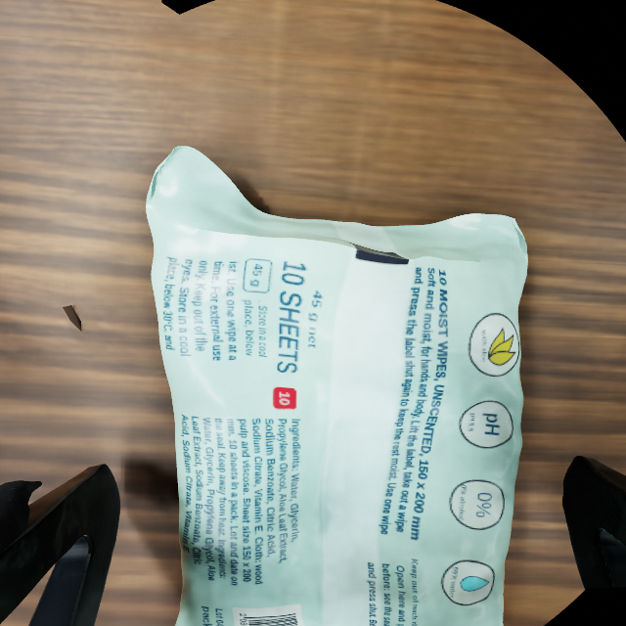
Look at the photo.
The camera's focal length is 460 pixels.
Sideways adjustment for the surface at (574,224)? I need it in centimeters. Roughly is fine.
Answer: right by 6
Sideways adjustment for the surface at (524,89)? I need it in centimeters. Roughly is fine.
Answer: right by 4
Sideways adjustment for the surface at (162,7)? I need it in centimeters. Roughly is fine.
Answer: left by 4
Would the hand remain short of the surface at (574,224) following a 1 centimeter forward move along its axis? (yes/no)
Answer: yes
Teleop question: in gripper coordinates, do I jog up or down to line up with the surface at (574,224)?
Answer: up
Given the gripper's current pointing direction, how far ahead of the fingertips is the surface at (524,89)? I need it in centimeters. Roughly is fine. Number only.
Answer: 3
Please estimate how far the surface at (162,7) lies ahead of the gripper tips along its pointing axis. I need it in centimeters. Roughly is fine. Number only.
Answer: 3
